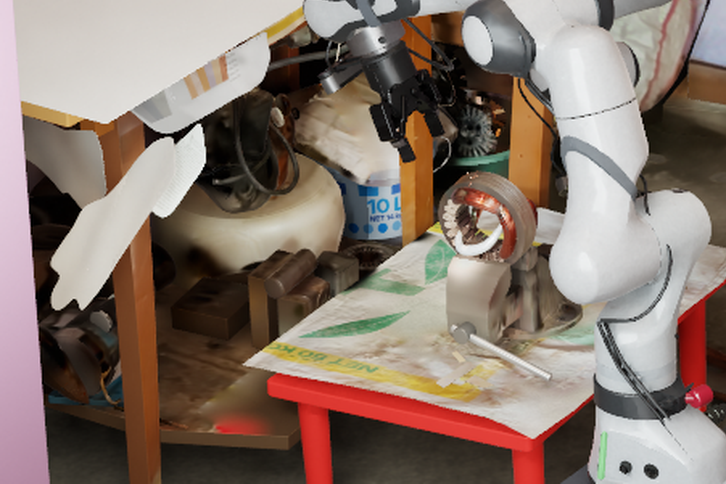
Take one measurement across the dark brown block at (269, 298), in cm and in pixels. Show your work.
True span ≈ 25.4 cm
Edge pixels: (183, 331), (322, 279)
Apparent span = √((322 − 183)² + (331 − 279)²) = 148 px
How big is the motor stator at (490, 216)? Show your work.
True span ≈ 15.4 cm
Edge pixels: (439, 206), (537, 226)
Apparent span = √((537 − 439)² + (226 − 206)²) = 100 px
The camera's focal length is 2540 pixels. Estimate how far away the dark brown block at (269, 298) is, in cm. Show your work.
Distance from the camera = focal length × true span / apparent span = 2540 × 25.4 / 148 = 435.9 cm
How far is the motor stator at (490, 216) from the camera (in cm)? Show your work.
Distance from the camera = focal length × true span / apparent span = 2540 × 15.4 / 100 = 391.2 cm
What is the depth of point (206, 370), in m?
4.085
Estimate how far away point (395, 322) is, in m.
4.030
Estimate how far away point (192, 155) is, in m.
3.600
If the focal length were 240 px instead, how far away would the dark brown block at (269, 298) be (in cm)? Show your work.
Distance from the camera = focal length × true span / apparent span = 240 × 25.4 / 148 = 41.2 cm
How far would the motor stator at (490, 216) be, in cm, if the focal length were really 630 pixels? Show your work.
Distance from the camera = focal length × true span / apparent span = 630 × 15.4 / 100 = 97.0 cm
